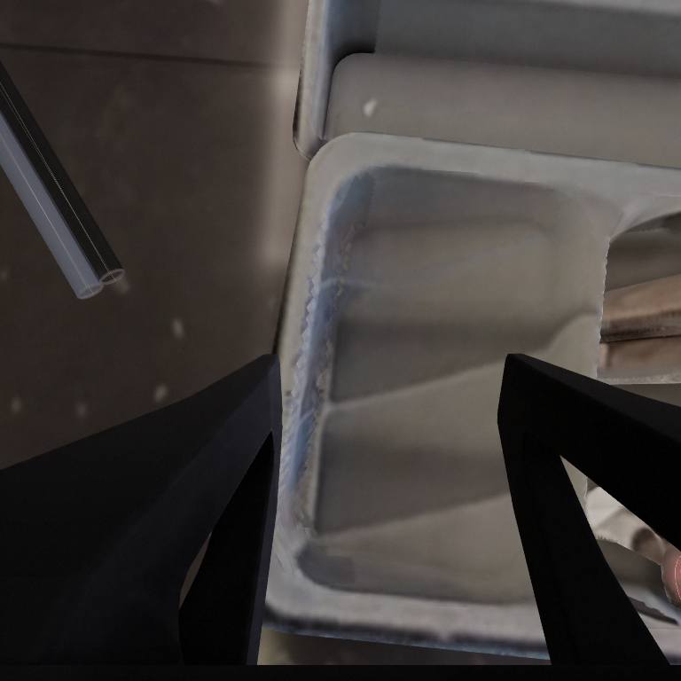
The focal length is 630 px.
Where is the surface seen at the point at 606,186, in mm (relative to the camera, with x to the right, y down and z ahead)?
(94, -54, 221)

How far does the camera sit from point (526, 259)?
0.771 feet

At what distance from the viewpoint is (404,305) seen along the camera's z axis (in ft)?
0.81

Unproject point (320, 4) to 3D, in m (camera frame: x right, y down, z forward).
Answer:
(-0.007, -0.125, 0.234)

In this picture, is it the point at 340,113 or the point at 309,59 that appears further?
the point at 340,113

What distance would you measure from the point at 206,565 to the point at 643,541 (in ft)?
0.63

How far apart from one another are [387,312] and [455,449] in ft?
0.19

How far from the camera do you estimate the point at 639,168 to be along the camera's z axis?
0.22 metres

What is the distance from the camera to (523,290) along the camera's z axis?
233 mm

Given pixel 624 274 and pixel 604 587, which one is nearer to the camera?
pixel 604 587

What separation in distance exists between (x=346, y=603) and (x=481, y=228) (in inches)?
5.69

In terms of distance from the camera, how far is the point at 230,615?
3.25 inches

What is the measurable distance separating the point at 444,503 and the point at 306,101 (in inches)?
6.09

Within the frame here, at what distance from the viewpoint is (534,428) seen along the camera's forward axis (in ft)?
0.30

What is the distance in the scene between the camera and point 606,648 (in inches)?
3.16

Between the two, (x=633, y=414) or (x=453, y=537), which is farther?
(x=453, y=537)

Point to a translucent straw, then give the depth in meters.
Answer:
(70, 248), 0.139 meters

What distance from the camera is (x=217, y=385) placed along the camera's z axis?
80 mm
